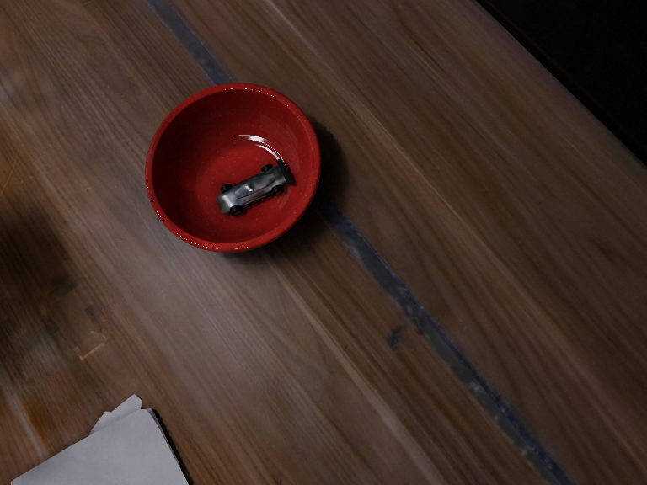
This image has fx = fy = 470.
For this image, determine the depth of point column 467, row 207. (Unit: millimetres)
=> 462
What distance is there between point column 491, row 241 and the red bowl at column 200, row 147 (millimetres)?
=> 305
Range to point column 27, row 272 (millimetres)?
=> 488
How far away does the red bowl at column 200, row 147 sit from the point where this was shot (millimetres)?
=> 486
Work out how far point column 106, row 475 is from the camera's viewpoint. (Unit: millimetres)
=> 426
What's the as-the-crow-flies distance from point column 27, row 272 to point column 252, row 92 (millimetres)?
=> 297
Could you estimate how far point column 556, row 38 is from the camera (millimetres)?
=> 465
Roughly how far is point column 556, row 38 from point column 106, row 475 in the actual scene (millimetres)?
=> 592
